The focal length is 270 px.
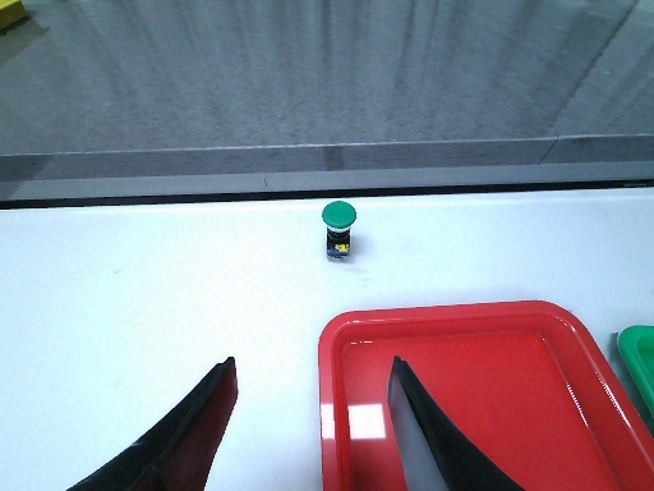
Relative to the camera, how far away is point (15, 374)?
27.6 cm

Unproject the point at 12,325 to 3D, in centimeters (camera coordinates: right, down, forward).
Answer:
(-35.6, 9.0, 30.4)

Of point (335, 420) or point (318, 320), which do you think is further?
point (318, 320)

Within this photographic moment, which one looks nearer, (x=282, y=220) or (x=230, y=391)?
(x=230, y=391)

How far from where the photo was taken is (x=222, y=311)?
0.31m

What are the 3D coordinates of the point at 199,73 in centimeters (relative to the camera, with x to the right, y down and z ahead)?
(-20.3, -27.4, 42.9)

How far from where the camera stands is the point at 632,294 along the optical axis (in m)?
0.31

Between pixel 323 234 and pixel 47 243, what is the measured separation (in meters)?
0.38

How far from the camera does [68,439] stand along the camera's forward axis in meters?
0.24

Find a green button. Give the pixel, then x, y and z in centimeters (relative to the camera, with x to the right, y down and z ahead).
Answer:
[337, 247], at (1.2, 0.2, 30.9)

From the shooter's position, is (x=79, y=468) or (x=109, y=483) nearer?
(x=109, y=483)

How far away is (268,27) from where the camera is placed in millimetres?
532

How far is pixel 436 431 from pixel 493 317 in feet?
0.73

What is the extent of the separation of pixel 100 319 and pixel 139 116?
262 mm

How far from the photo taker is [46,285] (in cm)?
33.1

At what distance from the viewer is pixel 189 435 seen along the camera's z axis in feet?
0.30

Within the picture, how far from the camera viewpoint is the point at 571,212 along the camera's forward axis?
0.38m

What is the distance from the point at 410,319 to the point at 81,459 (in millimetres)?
321
